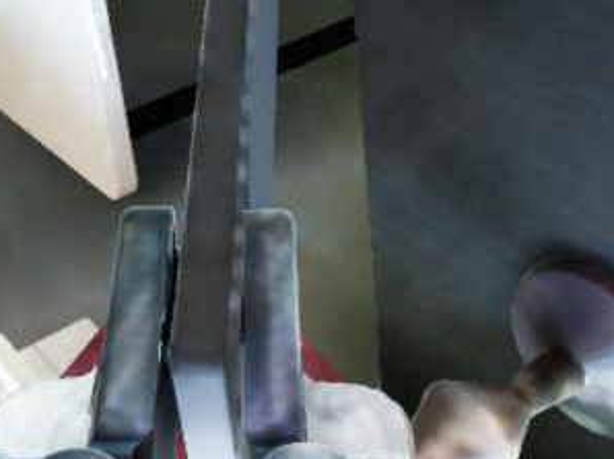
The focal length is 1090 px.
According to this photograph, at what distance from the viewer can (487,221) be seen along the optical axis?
53.9 cm

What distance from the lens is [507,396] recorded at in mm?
470

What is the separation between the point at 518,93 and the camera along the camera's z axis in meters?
0.48

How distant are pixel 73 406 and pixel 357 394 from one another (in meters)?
0.03

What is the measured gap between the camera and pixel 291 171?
98.7 centimetres

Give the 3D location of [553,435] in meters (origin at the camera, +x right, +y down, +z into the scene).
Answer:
(0.127, 0.107, 0.574)

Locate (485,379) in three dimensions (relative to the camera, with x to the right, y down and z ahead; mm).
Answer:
(97, 82, 602)

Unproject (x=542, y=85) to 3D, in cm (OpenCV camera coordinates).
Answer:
(10.1, -6.2, 46.8)

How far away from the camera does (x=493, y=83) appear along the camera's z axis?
0.49 metres

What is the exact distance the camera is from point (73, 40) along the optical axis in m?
0.89

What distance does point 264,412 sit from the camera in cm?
11.7

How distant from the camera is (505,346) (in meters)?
0.57

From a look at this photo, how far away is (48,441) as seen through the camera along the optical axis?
0.12 meters
